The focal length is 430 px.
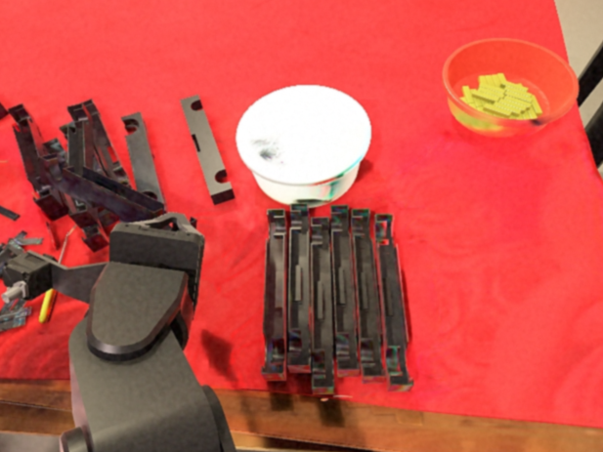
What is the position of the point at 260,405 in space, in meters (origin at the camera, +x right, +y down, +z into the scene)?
(-0.041, 0.178, 0.430)

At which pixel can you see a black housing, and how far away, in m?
[98,188], 0.438 m

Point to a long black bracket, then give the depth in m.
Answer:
(298, 334), 0.445 m

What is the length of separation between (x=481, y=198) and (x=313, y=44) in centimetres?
38.8

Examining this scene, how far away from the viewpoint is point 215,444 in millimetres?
225

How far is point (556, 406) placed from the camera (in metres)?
0.41

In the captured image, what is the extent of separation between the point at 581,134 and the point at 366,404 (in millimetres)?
462

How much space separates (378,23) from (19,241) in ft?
2.12

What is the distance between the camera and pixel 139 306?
27.1cm

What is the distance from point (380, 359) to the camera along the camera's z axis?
1.438ft

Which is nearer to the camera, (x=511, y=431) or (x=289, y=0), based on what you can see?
(x=511, y=431)

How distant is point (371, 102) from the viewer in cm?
64.7

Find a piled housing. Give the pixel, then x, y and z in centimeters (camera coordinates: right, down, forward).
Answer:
(77, 148), at (-30.4, -10.5, 58.8)

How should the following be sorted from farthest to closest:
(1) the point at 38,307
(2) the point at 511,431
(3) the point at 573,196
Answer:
(3) the point at 573,196 → (1) the point at 38,307 → (2) the point at 511,431

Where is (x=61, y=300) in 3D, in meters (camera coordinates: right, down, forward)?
(-0.280, 0.087, 0.505)

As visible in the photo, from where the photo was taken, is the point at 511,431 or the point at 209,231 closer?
the point at 511,431

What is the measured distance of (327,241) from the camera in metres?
0.52

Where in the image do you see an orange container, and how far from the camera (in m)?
[544,78], 0.625 m

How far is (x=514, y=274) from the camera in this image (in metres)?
0.49

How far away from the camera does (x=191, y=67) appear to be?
719 mm

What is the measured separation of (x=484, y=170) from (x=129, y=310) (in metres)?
0.47
